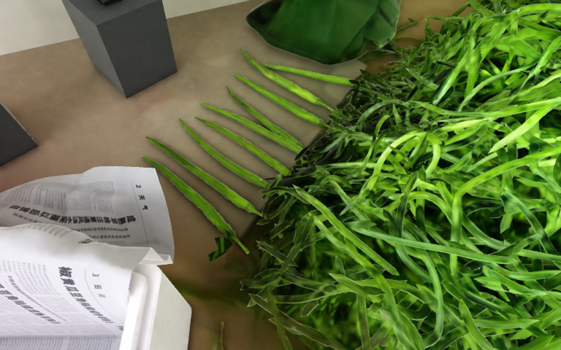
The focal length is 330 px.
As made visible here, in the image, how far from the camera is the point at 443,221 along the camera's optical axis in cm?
48.8

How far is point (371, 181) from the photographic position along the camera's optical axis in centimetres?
48.5

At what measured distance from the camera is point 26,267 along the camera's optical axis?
28.6cm

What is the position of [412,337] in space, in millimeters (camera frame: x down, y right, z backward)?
(203, 164, -405)

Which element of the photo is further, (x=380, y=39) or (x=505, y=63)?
(x=380, y=39)

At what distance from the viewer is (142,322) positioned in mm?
305

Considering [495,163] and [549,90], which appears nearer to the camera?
[549,90]

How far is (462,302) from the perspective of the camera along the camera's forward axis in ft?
1.31

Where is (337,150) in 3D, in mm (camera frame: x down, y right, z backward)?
(-45, 106, -602)

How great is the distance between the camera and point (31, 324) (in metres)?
0.40

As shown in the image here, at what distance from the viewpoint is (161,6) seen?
2.157 feet

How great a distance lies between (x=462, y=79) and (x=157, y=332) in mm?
579

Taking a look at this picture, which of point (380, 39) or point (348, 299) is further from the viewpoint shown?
point (380, 39)

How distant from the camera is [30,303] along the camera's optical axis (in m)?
0.33

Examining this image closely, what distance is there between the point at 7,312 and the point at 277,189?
1.241 feet

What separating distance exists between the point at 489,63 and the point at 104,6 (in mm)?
694

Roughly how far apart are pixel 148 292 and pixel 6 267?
121 millimetres
